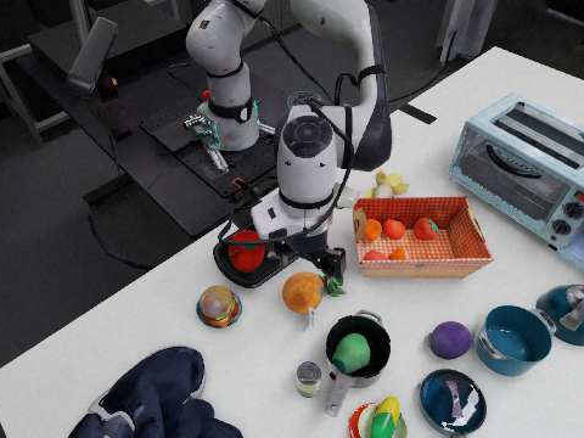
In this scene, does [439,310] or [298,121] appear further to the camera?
[439,310]

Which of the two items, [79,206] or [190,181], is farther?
[79,206]

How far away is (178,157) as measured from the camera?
1.302 metres

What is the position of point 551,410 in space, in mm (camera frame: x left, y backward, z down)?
(-465, -819, 344)

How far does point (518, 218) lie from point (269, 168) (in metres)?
0.646

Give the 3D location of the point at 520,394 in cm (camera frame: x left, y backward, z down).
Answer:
(-41.8, -83.7, 32.3)

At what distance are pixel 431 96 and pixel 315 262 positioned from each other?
2.957 feet

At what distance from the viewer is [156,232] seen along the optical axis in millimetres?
2056

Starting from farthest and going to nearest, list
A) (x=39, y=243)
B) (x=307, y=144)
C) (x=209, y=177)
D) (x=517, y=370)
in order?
(x=39, y=243)
(x=209, y=177)
(x=517, y=370)
(x=307, y=144)

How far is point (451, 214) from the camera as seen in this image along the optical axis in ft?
3.441

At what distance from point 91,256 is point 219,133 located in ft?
3.581

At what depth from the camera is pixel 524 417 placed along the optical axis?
2.659 ft

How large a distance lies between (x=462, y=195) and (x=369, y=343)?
1.657ft

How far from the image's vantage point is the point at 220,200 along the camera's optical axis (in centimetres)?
120.9

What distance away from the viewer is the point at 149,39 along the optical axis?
5.247 feet

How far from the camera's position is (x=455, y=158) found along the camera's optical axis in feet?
3.677

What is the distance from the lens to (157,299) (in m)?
0.958
